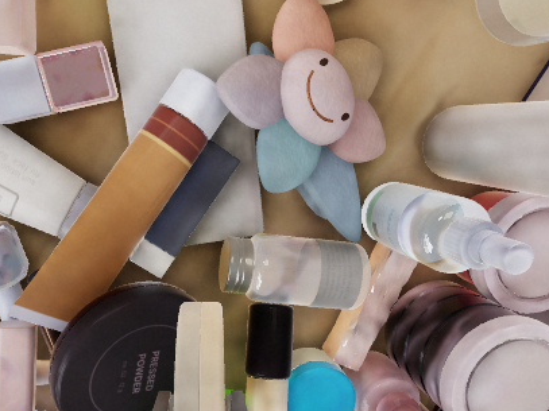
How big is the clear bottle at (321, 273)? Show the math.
Real size ≈ 6.6 cm
Edge pixels: (253, 266), (370, 278)
Size in pixels = √((370 − 253)² + (278 − 266)²) = 118 px
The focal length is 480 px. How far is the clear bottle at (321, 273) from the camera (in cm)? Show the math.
Depth = focal length × real size / size in pixels = 480 × 6.6 / 118 = 26.8 cm
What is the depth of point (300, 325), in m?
0.31
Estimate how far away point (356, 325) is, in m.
0.29
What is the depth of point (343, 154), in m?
0.26
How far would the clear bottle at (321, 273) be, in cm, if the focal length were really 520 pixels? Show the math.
Depth = focal length × real size / size in pixels = 520 × 6.6 / 118 = 29.1 cm
